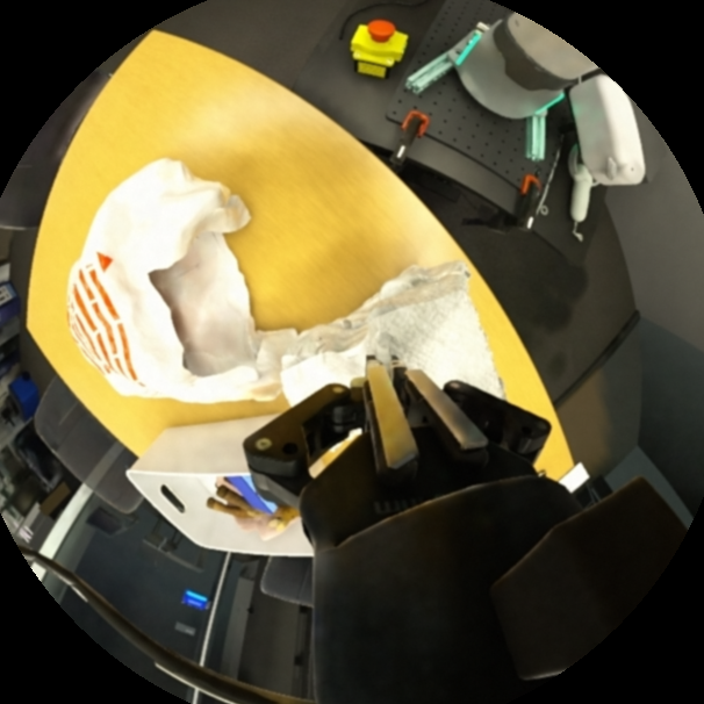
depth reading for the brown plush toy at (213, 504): 44.1 cm
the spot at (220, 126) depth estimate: 25.8 cm
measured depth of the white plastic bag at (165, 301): 36.8 cm
